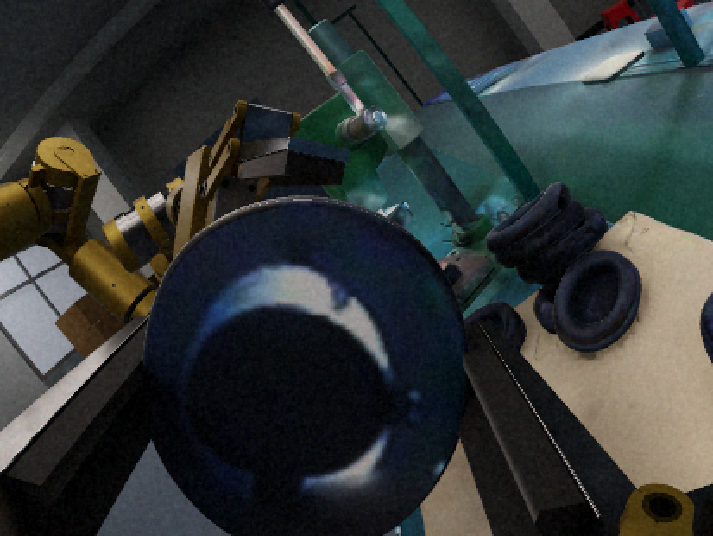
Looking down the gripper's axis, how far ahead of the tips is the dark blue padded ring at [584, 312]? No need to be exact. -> 23 centimetres
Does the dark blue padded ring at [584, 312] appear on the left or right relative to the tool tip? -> right
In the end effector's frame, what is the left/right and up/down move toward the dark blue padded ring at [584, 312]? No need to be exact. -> 22 centimetres right / 9 centimetres down
